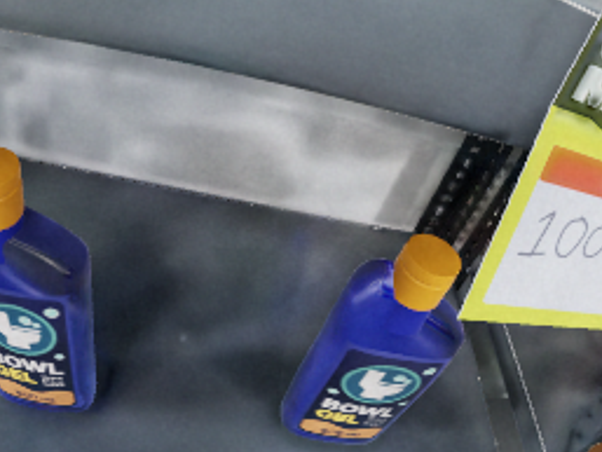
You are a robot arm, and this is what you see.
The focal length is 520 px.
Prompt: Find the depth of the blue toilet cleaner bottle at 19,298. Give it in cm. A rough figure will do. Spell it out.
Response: Twenty-seven centimetres.

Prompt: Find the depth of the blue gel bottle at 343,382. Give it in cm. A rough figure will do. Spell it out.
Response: Thirty-four centimetres.

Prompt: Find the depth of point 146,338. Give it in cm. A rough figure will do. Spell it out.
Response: Forty-four centimetres.

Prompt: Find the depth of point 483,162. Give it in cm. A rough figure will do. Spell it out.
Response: Fifty-eight centimetres.

